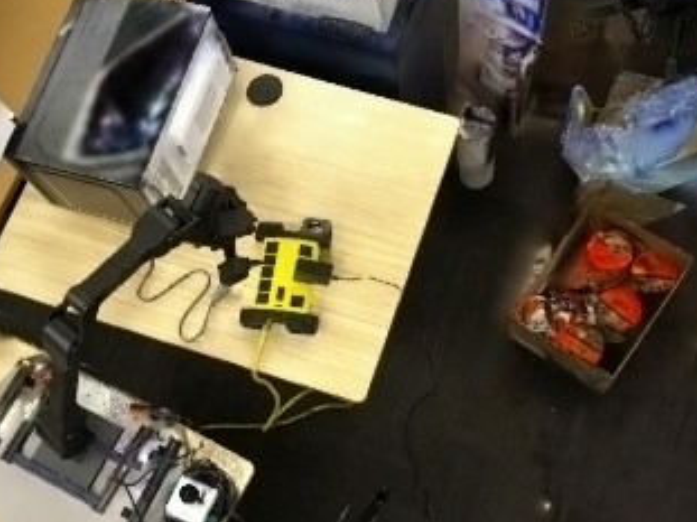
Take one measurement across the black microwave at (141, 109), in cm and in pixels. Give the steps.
Real span ≈ 36.5 cm
Edges: (40, 71), (210, 136)
Span in the image = √((210 − 40)² + (136 − 71)²) = 182 px
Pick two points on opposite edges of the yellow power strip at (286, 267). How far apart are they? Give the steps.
Real span ≈ 20.3 cm
Edges: (278, 324), (292, 231)
Span in the image = √((292 − 278)² + (324 − 231)²) = 94 px
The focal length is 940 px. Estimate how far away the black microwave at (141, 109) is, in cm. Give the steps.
Depth = focal length × real span / span in the image = 940 × 36.5 / 182 = 188.5 cm
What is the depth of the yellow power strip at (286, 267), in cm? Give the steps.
Depth = focal length × real span / span in the image = 940 × 20.3 / 94 = 203.0 cm
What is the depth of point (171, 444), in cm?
189.6
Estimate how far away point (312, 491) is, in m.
2.71
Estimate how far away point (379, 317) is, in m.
1.97
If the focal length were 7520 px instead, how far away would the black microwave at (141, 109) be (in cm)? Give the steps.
Depth = focal length × real span / span in the image = 7520 × 36.5 / 182 = 1508.1 cm
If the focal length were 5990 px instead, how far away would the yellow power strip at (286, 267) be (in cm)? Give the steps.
Depth = focal length × real span / span in the image = 5990 × 20.3 / 94 = 1293.6 cm
